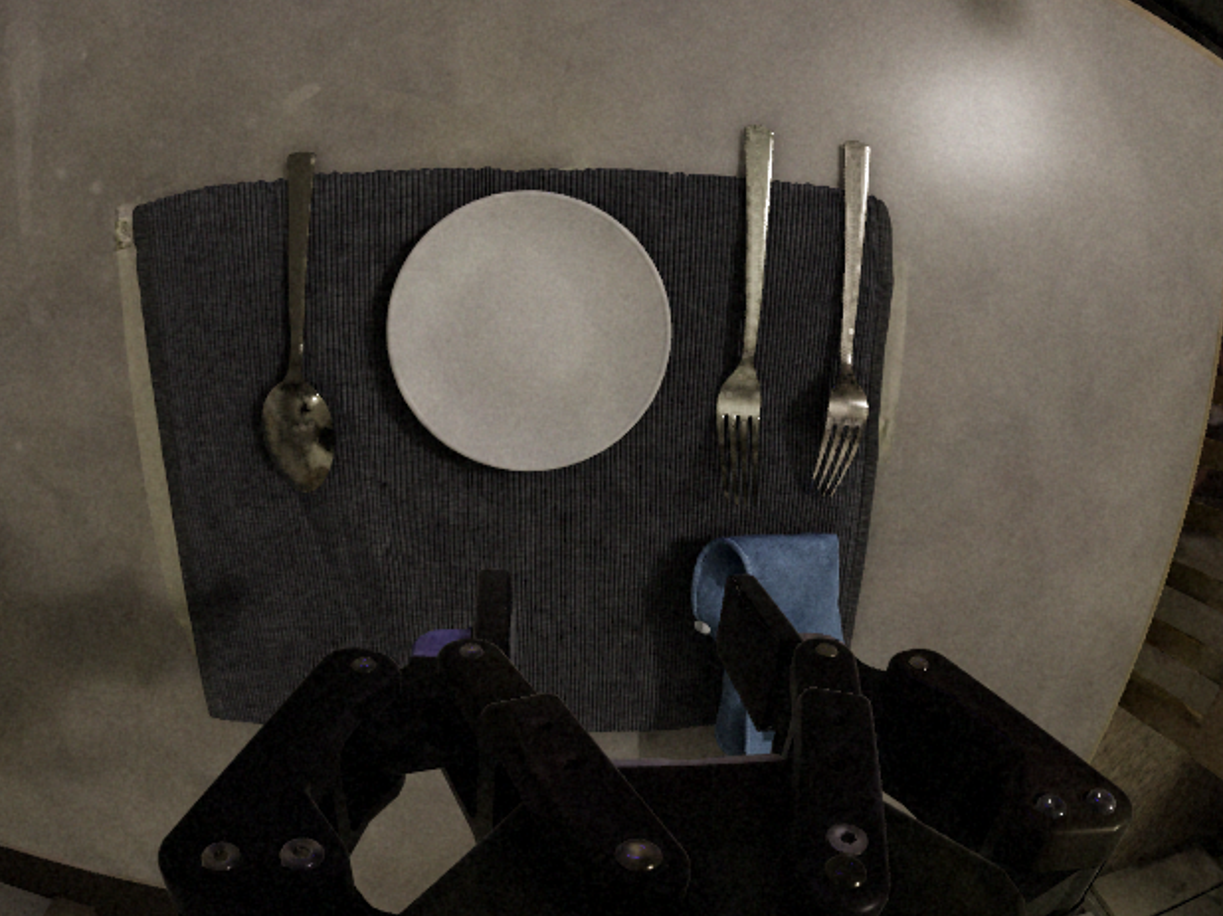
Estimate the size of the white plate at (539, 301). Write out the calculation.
Physical size ≈ 13.9 cm
Edges: (385, 330), (670, 330)
Apparent size = 670 - 385 = 285 px
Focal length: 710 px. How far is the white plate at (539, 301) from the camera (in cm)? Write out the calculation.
Depth = focal length × physical size / apparent size = 710 × 13.9 / 285 = 34.6 cm
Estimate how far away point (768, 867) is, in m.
0.07
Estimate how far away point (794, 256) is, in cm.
33.5
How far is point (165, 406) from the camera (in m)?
0.36
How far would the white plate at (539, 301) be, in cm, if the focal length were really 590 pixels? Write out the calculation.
Depth = focal length × physical size / apparent size = 590 × 13.9 / 285 = 28.8 cm
